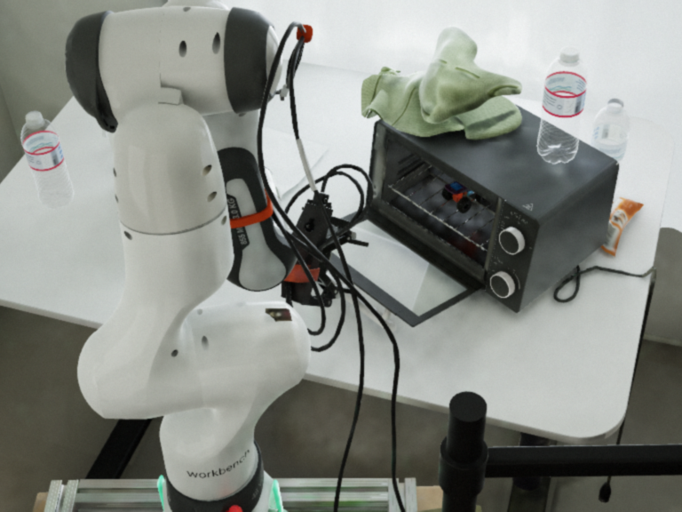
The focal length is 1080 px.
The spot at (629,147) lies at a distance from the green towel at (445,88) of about 52 cm.
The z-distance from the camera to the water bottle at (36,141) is 186 cm.
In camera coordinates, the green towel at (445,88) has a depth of 169 cm.
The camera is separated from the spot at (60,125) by 215 cm.
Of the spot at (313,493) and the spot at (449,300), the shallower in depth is the spot at (313,493).
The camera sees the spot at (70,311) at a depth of 180 cm.
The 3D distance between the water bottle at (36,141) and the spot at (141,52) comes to 88 cm.
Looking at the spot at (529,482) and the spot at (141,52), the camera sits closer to the spot at (141,52).
